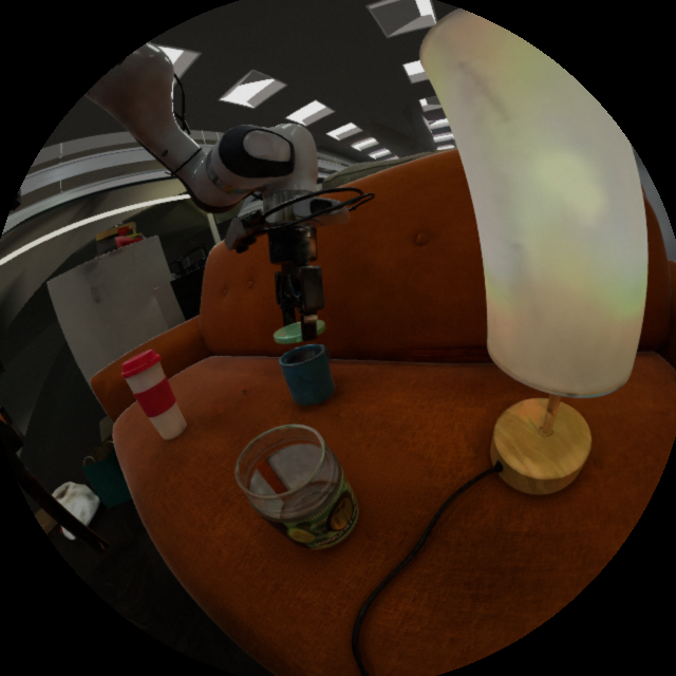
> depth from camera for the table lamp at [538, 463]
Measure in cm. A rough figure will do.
15 cm
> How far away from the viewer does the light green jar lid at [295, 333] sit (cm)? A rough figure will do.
36 cm
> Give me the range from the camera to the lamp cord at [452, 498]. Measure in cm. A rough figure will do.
16 cm
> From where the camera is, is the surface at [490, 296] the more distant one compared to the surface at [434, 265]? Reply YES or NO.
NO
